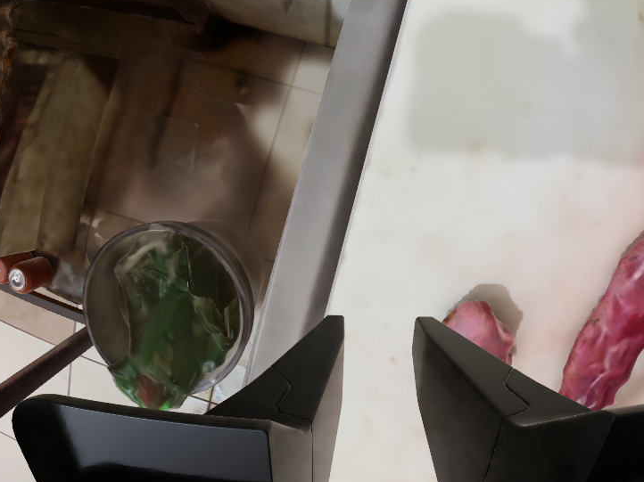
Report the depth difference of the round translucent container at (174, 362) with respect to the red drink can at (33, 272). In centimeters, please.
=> -21.4 centimeters
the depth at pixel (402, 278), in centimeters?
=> 23.7 centimeters
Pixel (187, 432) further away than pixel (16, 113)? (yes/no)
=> no
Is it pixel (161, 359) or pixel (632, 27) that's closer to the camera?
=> pixel (632, 27)
